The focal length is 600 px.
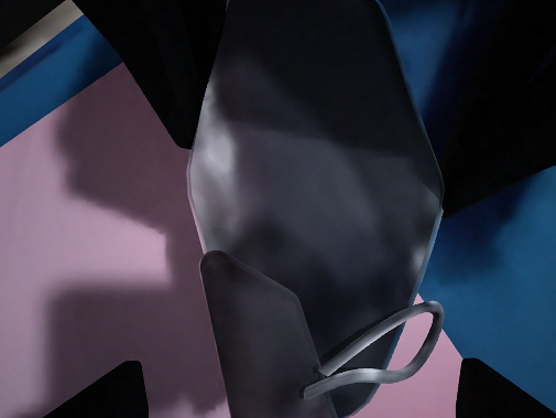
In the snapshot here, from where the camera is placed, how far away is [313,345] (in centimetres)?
10.9

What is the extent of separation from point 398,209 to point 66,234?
160mm

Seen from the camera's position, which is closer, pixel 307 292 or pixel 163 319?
pixel 307 292

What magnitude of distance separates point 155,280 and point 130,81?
0.077 meters

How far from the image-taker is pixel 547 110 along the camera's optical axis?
75 mm

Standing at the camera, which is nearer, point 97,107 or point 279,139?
point 279,139

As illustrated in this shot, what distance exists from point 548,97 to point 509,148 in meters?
0.011

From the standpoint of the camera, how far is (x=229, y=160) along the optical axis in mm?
117

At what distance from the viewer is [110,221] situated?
0.760 ft

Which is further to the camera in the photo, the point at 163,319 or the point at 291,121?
the point at 163,319

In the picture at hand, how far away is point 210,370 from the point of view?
229 millimetres

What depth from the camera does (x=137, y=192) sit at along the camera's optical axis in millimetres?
231

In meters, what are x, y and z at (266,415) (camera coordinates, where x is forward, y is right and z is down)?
(0.107, -0.002, 0.037)

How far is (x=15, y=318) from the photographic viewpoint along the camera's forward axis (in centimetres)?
23.4

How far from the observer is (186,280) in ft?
0.753

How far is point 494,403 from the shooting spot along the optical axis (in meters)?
0.091

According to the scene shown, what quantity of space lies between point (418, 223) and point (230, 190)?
0.036 metres

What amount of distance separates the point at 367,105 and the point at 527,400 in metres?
0.059

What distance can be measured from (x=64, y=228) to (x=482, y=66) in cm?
17.4

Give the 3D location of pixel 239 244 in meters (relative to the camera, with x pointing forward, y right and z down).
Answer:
(0.115, -0.007, 0.007)

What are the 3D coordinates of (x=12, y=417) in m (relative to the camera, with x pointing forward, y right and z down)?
(0.233, -0.102, 0.080)
